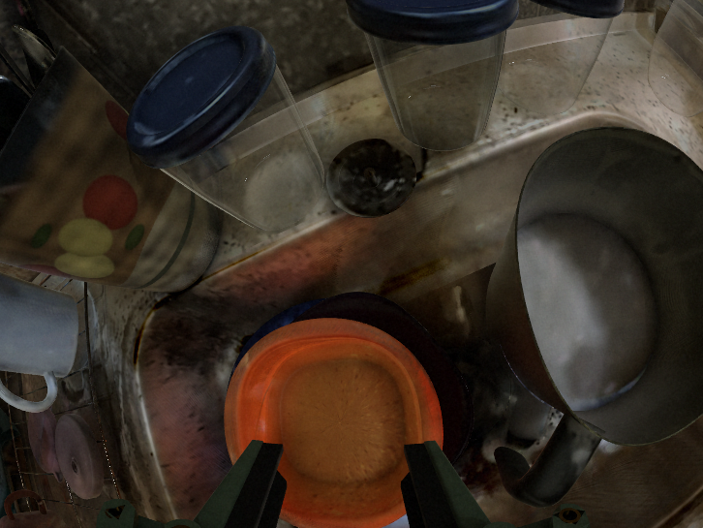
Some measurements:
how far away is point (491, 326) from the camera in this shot 23 cm.
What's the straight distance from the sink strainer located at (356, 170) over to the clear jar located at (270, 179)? 7 cm.
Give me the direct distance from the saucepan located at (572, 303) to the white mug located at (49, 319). 41 cm.
